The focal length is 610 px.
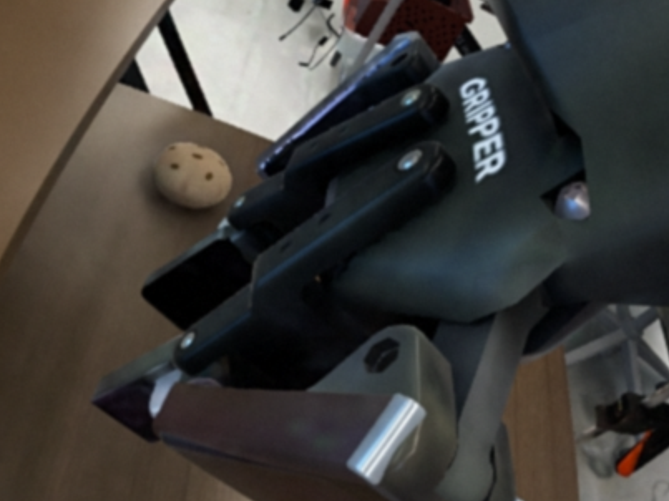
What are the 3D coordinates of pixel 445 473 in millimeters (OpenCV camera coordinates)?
(14, 27, 69)

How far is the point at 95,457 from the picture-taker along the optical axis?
28.9cm

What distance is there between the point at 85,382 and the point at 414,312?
27.2 centimetres

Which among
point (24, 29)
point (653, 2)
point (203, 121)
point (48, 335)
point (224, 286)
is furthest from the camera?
point (203, 121)

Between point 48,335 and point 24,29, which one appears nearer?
point 24,29

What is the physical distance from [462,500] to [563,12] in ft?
0.21

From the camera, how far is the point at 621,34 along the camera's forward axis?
7.0 cm

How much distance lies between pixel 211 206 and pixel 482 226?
35.8 cm

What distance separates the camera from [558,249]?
0.262ft

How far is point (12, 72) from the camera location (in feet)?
0.82

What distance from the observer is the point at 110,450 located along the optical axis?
0.968 ft

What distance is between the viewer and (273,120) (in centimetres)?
168.4

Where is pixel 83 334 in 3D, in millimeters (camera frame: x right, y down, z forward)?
(-144, 47, 328)

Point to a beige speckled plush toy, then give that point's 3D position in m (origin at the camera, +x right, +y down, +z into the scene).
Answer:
(188, 178), at (-0.096, -0.048, 0.393)

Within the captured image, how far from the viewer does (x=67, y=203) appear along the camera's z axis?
0.38 m

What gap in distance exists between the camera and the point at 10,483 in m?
0.26

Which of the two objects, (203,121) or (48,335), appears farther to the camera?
(203,121)

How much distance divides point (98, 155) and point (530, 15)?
1.273ft
